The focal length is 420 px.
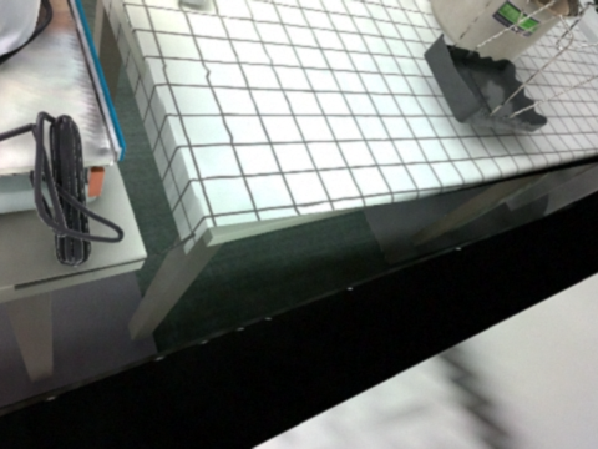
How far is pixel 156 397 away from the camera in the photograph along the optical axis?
974mm

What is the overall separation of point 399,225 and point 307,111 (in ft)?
3.873

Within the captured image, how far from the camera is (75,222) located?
28.0 centimetres

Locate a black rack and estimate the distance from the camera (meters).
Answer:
(490, 94), 0.716 meters

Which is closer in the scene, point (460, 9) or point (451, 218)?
point (460, 9)

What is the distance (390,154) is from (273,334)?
0.771 meters

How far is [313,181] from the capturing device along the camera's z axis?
0.475 metres

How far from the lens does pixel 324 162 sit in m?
0.498

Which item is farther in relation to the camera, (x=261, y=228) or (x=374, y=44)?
(x=374, y=44)

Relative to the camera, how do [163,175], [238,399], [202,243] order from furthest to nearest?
[238,399] > [202,243] > [163,175]

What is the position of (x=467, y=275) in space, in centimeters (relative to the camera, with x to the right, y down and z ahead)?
(64.7, 19.5, 169.7)

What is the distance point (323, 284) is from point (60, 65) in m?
1.121

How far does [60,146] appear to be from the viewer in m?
0.261

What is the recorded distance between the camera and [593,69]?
1076mm

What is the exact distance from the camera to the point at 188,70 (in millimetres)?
462

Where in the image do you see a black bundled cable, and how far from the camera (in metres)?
[72,220], 0.279 metres

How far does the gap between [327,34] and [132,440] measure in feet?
2.996

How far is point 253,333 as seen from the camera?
1.164 metres

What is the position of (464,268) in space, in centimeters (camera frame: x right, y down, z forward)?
(63.5, 17.2, 170.4)
